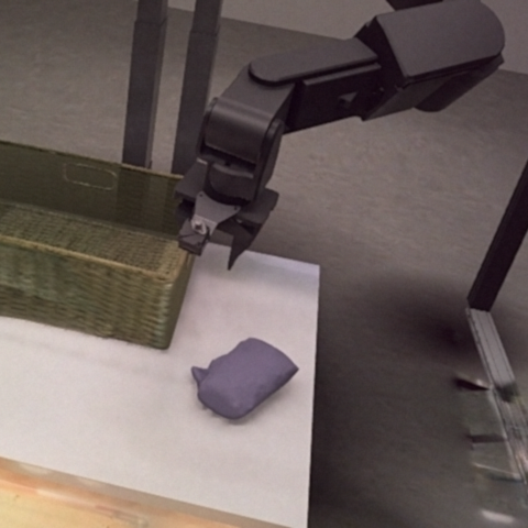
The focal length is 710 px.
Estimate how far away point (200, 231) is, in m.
0.694
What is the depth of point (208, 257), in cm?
110.9
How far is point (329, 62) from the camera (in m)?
0.743
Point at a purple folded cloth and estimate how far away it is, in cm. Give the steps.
Position in the image: (266, 369)
Endpoints: (199, 401), (286, 355)
Size in the image = sqrt((286 - 199)**2 + (401 - 355)**2) = 98 px
Real size ~ 11.8 cm
Depth = focal length * real size / size in the image = 710 * 11.8 / 98 = 85.5 cm
